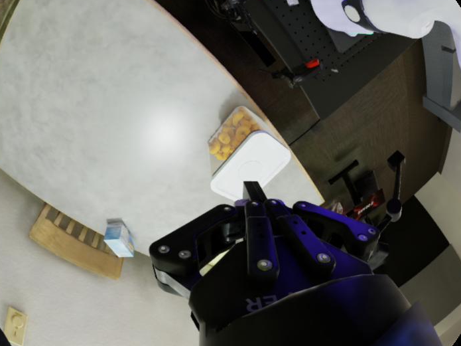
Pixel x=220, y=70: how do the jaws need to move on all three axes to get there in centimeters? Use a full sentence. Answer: Reaching pixel x=220, y=70 means the fingers travel 1.4 cm left, 14.3 cm up and 31.1 cm forward.
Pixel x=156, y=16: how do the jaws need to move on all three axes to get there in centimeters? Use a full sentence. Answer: Reaching pixel x=156, y=16 means the fingers travel 14.7 cm left, 26.2 cm up and 25.6 cm forward.
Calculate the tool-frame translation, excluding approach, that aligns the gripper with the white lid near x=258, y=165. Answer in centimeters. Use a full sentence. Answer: To line the gripper up with the white lid near x=258, y=165 in its own frame, it should move 5.6 cm right and 4.6 cm down.
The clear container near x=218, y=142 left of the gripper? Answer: Yes
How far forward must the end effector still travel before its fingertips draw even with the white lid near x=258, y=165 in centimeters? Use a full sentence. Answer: Counting only the direction the gripper points, the white lid near x=258, y=165 is ahead of the jaw tips by 21.2 cm.
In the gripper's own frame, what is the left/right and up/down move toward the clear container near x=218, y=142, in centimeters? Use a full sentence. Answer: To center the clear container near x=218, y=142 on the tool axis, the gripper moves 1.8 cm left and 2.0 cm down.
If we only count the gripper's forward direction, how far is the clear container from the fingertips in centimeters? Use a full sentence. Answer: The clear container lies ahead of the gripper tips, along the gripper axis, by 29.9 cm.
